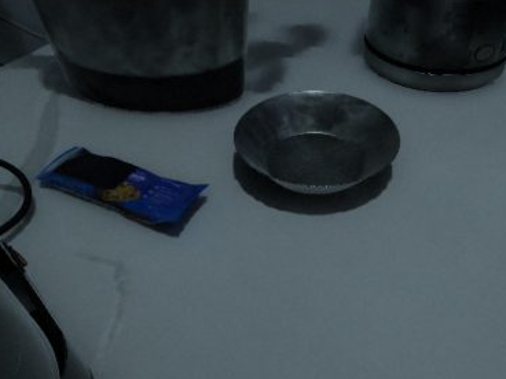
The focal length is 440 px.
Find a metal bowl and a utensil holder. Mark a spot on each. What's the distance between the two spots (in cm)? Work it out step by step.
Metal bowl: at (301, 155), depth ≈ 38.2 cm
Utensil holder: at (117, 13), depth ≈ 36.0 cm
Offset in the image plane ≈ 18.9 cm
Depth offset = 38.2 - 36.0 = 2.2 cm
Straight-line distance = √(offset in the image plane² + depth offset²) = √(18.9² + 2.2²) = 19.0 cm
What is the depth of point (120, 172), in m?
0.35
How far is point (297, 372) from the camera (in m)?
0.25
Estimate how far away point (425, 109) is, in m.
0.43
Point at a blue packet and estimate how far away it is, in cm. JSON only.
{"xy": [80, 164], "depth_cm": 35.8}
